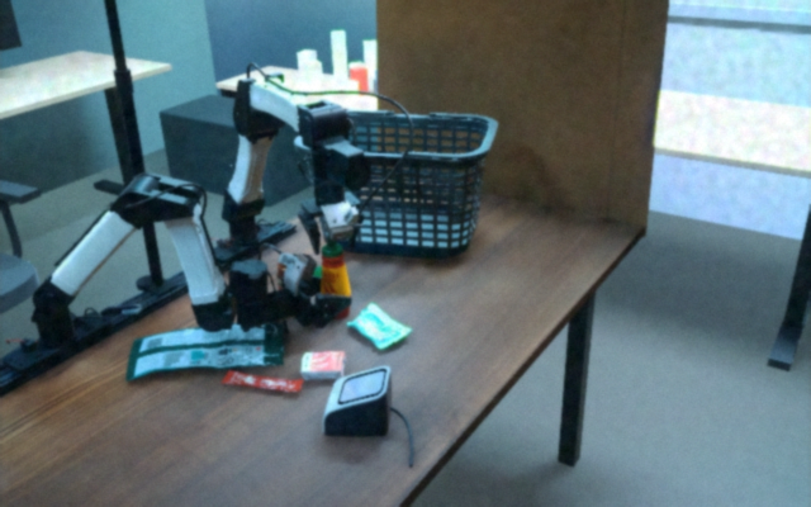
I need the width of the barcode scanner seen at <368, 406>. around 0.3 feet
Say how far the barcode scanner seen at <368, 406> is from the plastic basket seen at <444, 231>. around 2.0 feet
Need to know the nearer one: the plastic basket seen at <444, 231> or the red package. the red package
